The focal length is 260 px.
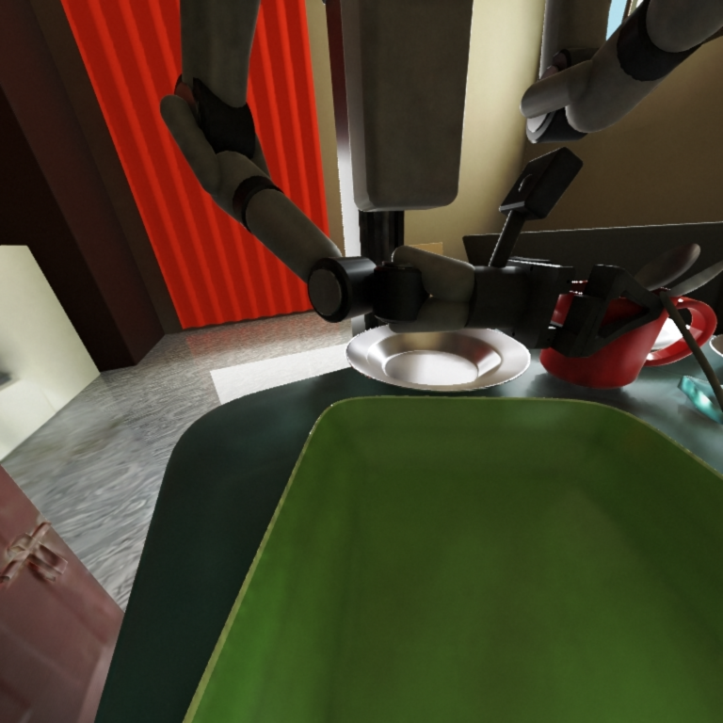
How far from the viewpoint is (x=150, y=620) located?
4.75 inches

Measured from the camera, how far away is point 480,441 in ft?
0.62

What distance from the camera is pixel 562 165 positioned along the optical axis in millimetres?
185

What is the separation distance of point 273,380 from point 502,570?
1.77m

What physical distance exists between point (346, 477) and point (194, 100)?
424 millimetres

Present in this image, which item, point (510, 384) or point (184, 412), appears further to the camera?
point (184, 412)

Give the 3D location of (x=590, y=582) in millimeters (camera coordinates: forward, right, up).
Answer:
(120, 106, -102)

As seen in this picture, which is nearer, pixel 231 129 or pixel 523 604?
pixel 523 604

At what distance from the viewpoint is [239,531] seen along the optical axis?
0.512 feet

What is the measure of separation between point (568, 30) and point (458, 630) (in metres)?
0.59

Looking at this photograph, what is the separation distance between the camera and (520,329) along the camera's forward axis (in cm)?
22.9

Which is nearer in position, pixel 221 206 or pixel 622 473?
pixel 622 473

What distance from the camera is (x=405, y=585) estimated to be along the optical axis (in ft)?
0.40

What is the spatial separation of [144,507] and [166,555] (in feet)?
3.70

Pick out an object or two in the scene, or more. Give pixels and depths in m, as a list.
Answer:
- metal spoon (674, 259): 0.243 m

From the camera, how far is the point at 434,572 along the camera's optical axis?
0.416 ft

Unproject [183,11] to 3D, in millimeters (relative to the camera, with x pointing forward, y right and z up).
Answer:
(261, -179, 352)

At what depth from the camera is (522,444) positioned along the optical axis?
18.5cm
